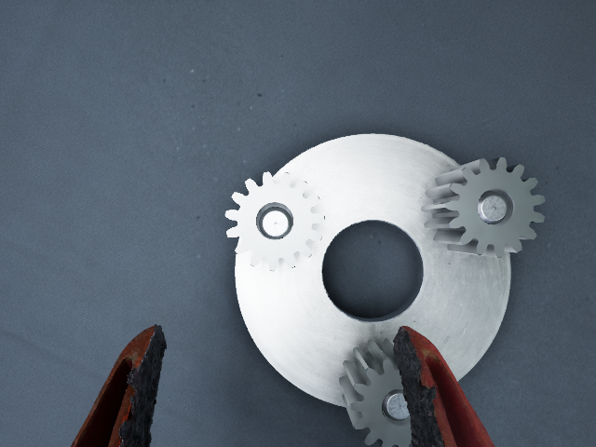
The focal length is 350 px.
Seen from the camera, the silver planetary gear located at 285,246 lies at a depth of 5.7 inches.
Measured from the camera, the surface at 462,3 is 7.4 inches away.
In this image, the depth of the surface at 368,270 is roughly 7.2 inches.
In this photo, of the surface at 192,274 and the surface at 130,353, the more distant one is the surface at 192,274.
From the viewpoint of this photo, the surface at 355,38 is 7.2 inches away.
